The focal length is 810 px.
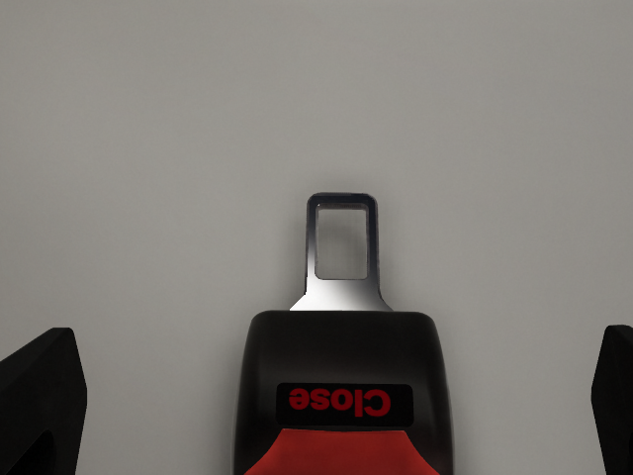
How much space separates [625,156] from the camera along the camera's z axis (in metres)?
0.253

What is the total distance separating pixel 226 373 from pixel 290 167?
7.0 centimetres

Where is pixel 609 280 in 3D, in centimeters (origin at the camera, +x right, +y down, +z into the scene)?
(8.2, 1.2, 23.0)

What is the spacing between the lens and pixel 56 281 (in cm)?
23.2

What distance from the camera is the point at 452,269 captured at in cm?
23.2

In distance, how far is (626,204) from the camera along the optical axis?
0.798 feet

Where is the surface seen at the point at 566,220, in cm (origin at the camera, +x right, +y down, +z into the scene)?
(7.3, -0.5, 24.1)

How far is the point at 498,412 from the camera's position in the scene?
20.9cm

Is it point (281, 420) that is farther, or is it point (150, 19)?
point (150, 19)

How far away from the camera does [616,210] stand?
9.53 inches

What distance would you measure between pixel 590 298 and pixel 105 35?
18.4cm

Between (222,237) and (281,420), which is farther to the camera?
(222,237)

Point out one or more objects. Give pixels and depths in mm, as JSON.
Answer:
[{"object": "black buckle tongue clip", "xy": [359, 353], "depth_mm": 186}]

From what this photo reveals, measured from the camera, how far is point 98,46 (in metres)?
0.282

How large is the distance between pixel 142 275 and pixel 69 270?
0.022 metres

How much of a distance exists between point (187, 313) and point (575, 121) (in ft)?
0.447

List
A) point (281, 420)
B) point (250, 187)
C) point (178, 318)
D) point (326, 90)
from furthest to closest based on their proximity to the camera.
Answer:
point (326, 90) > point (250, 187) > point (178, 318) > point (281, 420)

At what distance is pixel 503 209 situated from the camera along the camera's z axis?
0.243 metres
